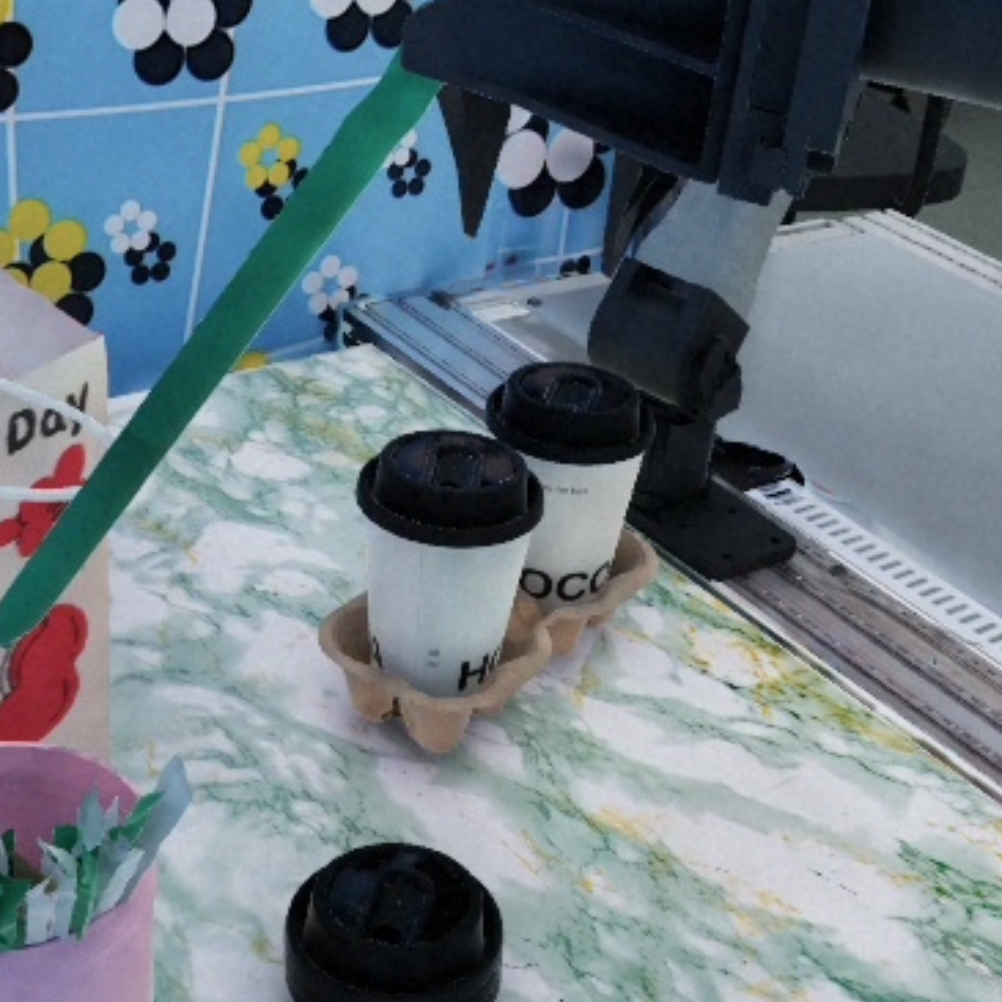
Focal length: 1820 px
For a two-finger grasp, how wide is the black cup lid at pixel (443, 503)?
90 mm
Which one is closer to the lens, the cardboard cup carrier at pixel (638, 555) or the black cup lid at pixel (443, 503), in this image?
the black cup lid
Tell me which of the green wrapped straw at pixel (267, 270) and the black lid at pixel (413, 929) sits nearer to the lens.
the green wrapped straw
